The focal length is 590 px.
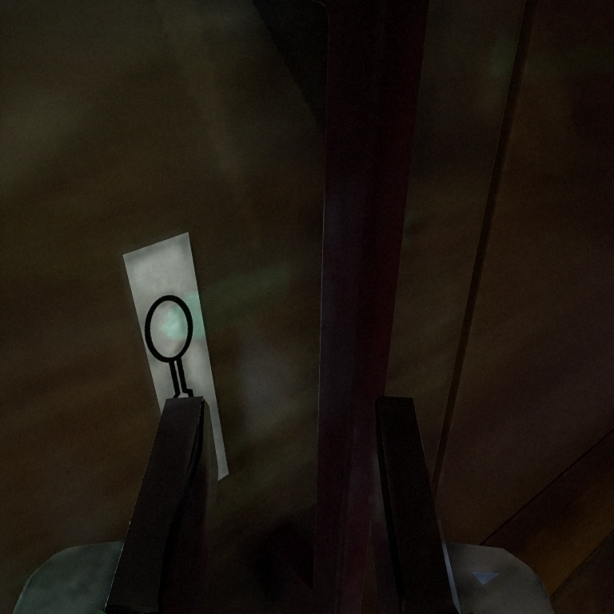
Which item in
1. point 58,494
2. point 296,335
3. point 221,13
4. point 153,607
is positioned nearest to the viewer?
point 153,607

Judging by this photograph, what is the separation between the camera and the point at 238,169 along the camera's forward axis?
0.371 ft

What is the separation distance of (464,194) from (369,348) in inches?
2.96

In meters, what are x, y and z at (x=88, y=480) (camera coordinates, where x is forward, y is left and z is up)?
(0.125, 0.046, -0.037)

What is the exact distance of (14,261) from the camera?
9.4cm

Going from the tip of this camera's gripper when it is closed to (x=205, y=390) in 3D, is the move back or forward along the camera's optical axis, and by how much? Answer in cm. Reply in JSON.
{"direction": "forward", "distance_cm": 2.7}

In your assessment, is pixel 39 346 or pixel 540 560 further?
pixel 540 560

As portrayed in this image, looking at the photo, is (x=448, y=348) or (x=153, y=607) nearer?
(x=153, y=607)

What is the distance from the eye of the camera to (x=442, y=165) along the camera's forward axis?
0.152 m

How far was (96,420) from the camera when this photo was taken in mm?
119

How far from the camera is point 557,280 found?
0.752 ft

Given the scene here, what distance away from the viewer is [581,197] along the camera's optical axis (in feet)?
0.687

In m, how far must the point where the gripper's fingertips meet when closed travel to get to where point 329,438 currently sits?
0.022

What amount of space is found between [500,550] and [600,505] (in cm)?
39.3

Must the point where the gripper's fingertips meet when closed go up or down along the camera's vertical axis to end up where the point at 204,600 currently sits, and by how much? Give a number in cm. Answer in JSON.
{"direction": "down", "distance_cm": 6.5}

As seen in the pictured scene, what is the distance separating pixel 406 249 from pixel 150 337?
75 mm

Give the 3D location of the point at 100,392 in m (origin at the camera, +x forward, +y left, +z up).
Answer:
(0.117, 0.041, -0.017)

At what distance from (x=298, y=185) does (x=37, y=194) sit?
0.172ft

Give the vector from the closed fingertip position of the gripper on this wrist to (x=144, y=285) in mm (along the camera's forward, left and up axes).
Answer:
(4, 27, 27)

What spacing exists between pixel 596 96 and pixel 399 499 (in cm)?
15.7

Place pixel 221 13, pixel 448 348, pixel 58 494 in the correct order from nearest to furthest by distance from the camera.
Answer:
pixel 221 13, pixel 58 494, pixel 448 348

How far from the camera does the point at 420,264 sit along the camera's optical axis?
16.6 centimetres

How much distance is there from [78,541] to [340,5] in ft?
0.394

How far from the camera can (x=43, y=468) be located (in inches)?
4.58

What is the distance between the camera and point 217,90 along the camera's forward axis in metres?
0.103

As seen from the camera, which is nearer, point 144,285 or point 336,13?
point 336,13

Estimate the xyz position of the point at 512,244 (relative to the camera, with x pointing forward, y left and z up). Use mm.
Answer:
(193, -67, 21)
